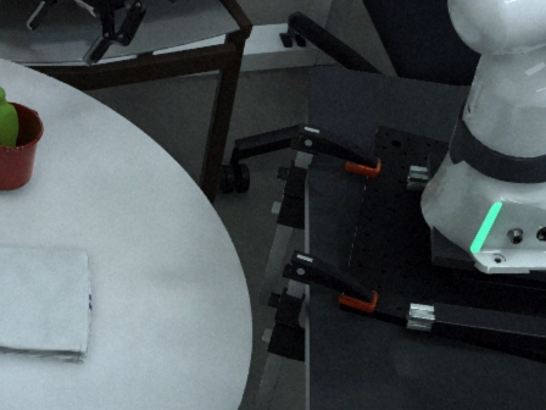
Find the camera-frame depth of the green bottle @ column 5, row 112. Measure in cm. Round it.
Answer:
Roughly 273 centimetres
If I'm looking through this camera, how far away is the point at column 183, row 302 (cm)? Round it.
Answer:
Roughly 269 centimetres
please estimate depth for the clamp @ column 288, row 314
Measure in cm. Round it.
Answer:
Roughly 245 centimetres
